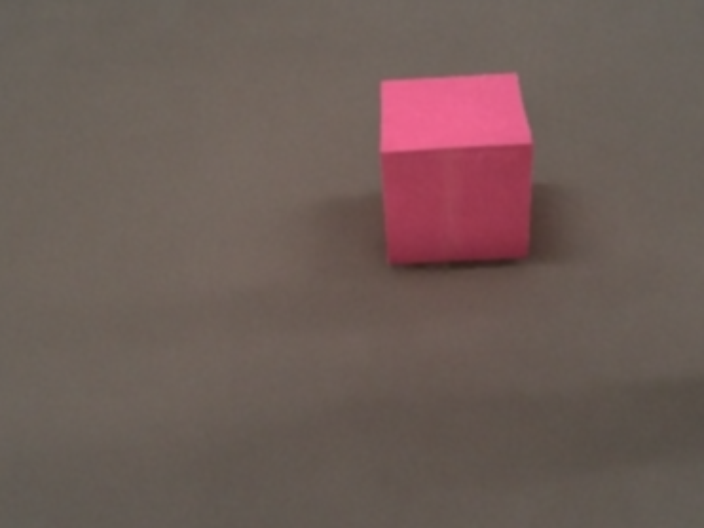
The picture puts the spot at pixel (334, 443) at a depth of 33.4 centimeters.
In camera coordinates, the red block near (435, 150) has a depth of 37.2 centimeters.
The estimated depth of the spot at pixel (171, 502) from the camera is 32.0 centimeters.
Seen from the camera, the spot at pixel (503, 302) lies at a depth of 38.5 centimeters.
The real-world distance between the red block near (435, 150) and the spot at pixel (171, 502) is approximately 16.6 centimeters.
The camera sees the spot at pixel (695, 382) at a depth of 34.2 centimeters.
In camera coordinates, the spot at pixel (95, 211) has a depth of 46.1 centimeters.
